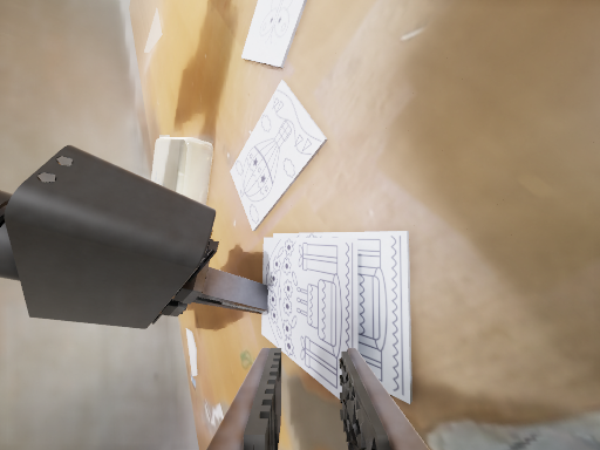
How far off is the torn white paper scrap at <193, 369> from whoever took this picture? (Unit: centimeters)
33.3
How far off is the off-white scrap at <152, 36> from whoever took this picture? (Unit: centimeters)
65.8
How far off is the white birthday cake card at <326, 270> from whoever took this picture? (Unit: centimeters)
14.7
How far off is the spot at <389, 241> from whoever took this picture? (Unit: centimeters)
13.6
How far off is the spot at <36, 197> from whoever took this picture? (Unit: centimeters)
8.9
How far off is the spot at <305, 315> from whoever took this picture? (Unit: centimeters)
16.4
Depth of the spot at <101, 243> from the viewer? (Unit: centimeters)
10.2
